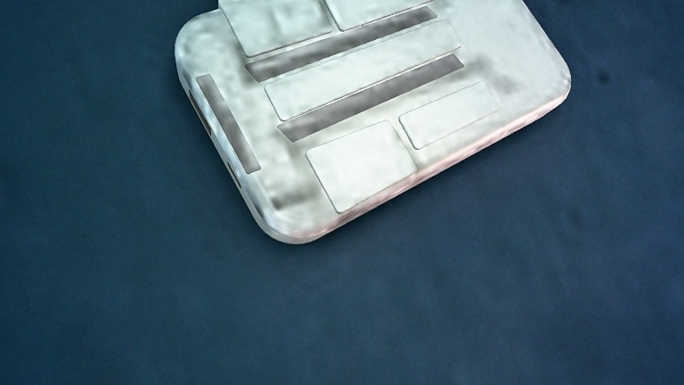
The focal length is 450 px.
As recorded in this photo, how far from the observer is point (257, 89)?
114 mm

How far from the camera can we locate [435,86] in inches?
5.03

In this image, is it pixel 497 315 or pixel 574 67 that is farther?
pixel 574 67

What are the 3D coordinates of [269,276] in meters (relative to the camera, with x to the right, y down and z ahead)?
(-0.019, 0.022, 0.116)

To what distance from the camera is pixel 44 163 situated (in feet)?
0.365

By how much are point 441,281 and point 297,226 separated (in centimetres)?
4.7

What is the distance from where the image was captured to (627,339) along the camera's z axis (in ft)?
0.449

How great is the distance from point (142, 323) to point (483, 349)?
8.9 cm

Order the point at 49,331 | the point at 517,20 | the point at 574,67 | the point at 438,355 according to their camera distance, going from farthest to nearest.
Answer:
the point at 574,67
the point at 517,20
the point at 438,355
the point at 49,331

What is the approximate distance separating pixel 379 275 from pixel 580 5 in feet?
0.451

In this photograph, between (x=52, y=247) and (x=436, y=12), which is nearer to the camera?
(x=52, y=247)

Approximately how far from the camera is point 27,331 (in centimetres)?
10.0

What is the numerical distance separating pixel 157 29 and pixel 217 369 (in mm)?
95

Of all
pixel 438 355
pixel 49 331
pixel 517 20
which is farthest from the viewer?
pixel 517 20

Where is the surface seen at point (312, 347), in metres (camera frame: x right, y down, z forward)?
(-0.008, 0.039, 0.114)

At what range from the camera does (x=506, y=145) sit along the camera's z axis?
14.7 centimetres

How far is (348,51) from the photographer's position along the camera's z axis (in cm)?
12.4

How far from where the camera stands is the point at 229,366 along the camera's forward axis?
0.354ft

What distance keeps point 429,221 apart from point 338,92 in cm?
4.6

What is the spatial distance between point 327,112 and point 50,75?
0.241ft

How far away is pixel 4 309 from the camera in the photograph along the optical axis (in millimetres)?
100

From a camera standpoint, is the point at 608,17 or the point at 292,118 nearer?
the point at 292,118

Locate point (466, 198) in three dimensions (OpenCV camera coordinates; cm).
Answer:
(3.8, 0.2, 13.8)
